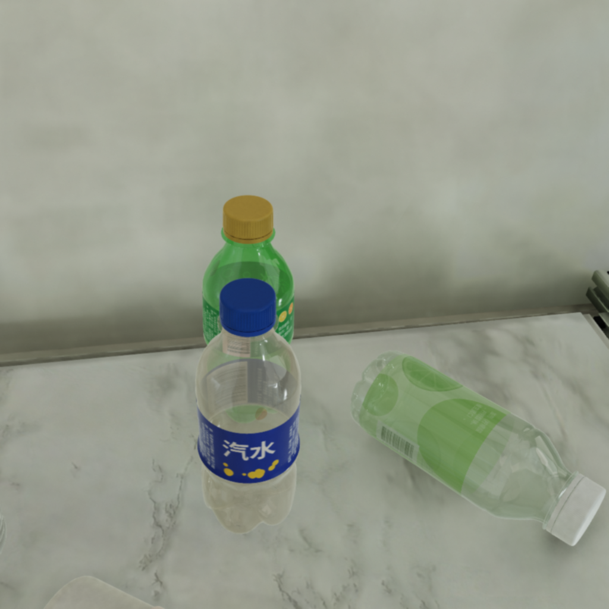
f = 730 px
> I'm wondering whether the plastic bottle at (472, 424) is less wide than 1.5 inches.
No
> What depth does the camera see the plastic bottle at (472, 424) at? No need to be exact.
The plastic bottle at (472, 424) sits about 17 inches away.
> From the image, estimate how long the plastic bottle at (472, 424) really is. No need to be exact.
About 6 inches, I think.
